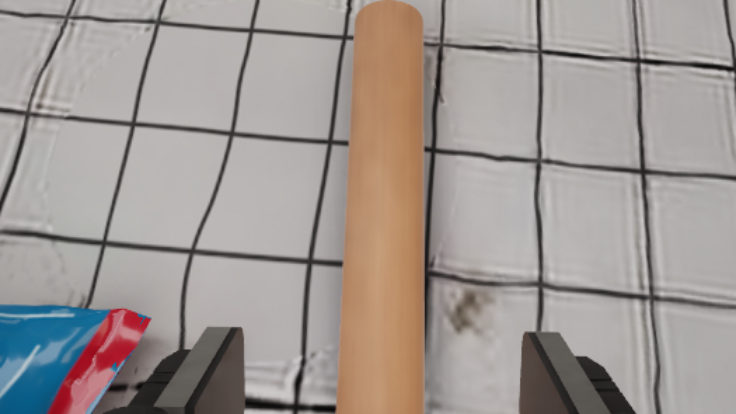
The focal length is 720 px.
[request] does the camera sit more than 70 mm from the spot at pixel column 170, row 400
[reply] yes
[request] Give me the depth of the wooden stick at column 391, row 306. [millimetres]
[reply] 218
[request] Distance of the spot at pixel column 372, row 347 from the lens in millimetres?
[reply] 214
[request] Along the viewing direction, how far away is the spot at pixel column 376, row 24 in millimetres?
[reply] 258
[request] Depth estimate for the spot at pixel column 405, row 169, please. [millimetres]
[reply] 237
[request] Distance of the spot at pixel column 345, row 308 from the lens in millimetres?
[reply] 224
